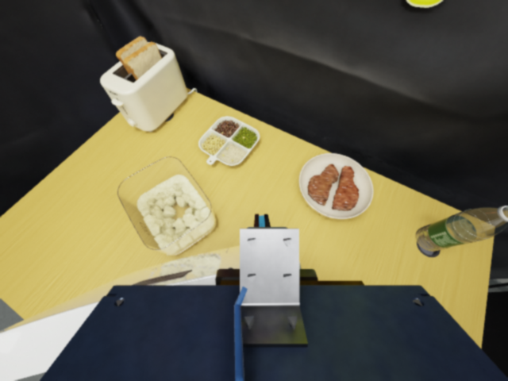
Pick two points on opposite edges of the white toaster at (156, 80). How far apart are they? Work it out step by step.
Real size: about 23.2 cm
Edges: (119, 110), (178, 63)
Apparent size = sqrt((178 - 119)^2 + (110 - 63)^2) = 75 px
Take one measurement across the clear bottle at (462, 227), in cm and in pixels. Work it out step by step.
Real size: about 6.8 cm
Edges: (459, 212), (466, 243)
Apparent size = sqrt((466 - 459)^2 + (243 - 212)^2) = 32 px
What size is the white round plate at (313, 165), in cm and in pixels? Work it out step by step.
Real size: about 20.7 cm
Edges: (299, 186), (372, 186)
Apparent size = 372 - 299 = 73 px
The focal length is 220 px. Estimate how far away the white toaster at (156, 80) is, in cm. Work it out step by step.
Distance = focal length * real size / apparent size = 220 * 23.2 / 75 = 68.1 cm
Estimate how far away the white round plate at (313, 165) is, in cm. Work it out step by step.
Distance = focal length * real size / apparent size = 220 * 20.7 / 73 = 62.4 cm
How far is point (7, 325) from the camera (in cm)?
112.9
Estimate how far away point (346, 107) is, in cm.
69.7
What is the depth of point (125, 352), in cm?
8.3
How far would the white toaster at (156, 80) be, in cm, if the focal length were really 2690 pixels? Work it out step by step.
Distance = focal length * real size / apparent size = 2690 * 23.2 / 75 = 832.1 cm
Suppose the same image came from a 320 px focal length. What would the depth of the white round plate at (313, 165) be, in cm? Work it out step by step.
Distance = focal length * real size / apparent size = 320 * 20.7 / 73 = 90.7 cm
